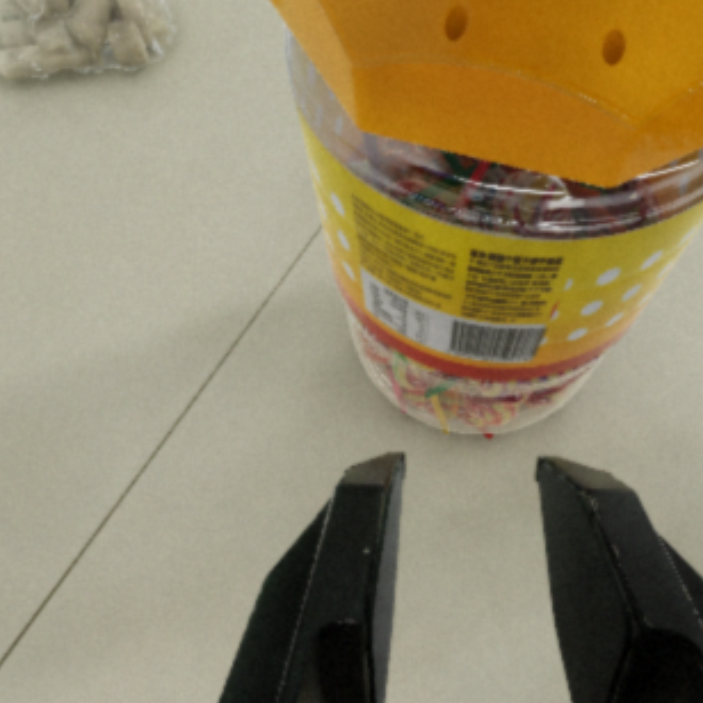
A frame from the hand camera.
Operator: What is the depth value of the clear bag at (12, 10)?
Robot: 18 inches.
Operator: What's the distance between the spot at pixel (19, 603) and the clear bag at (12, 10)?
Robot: 15 inches.
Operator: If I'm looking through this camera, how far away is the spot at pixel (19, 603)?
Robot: 10 inches.
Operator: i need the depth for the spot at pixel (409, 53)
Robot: 5 inches.
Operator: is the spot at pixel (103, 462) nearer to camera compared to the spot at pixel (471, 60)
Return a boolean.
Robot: False
